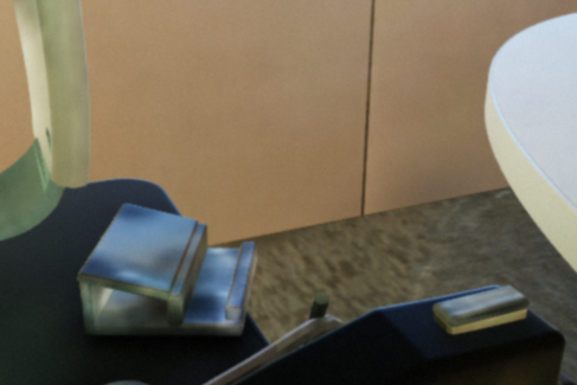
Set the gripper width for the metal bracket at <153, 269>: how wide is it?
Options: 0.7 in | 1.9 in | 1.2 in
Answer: 1.9 in
